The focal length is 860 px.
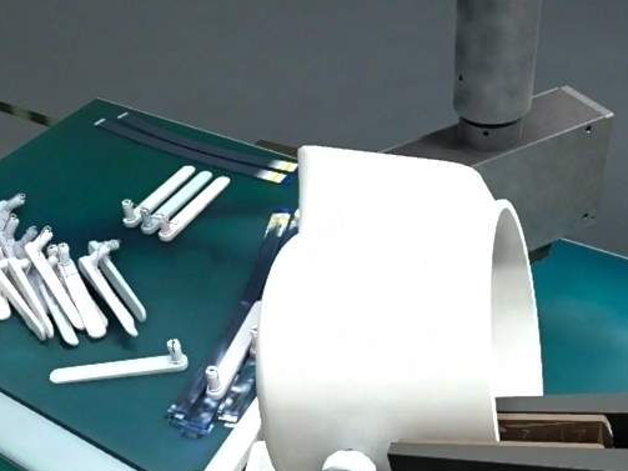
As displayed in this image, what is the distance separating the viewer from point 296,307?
0.701 ft

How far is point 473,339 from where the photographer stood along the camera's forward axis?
0.192m

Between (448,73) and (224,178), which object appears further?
(448,73)

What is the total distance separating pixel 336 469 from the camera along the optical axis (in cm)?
19.7

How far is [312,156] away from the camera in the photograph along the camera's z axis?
242mm

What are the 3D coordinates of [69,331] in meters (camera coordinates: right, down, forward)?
(-0.194, 0.076, 0.675)

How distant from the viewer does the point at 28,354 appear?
2.199 ft

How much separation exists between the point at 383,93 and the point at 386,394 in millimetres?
2279

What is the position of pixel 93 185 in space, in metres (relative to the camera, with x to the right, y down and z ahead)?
(-0.220, -0.050, 0.855)

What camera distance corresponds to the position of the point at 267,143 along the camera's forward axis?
163.8 cm

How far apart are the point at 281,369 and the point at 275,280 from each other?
0.081ft

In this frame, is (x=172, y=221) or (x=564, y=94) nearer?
(x=564, y=94)

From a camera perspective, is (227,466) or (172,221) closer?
(227,466)

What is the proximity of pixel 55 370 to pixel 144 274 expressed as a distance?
4.90 inches

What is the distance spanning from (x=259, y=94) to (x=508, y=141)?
203.6 cm

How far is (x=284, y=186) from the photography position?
82.7cm

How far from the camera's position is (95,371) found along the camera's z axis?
2.109 feet
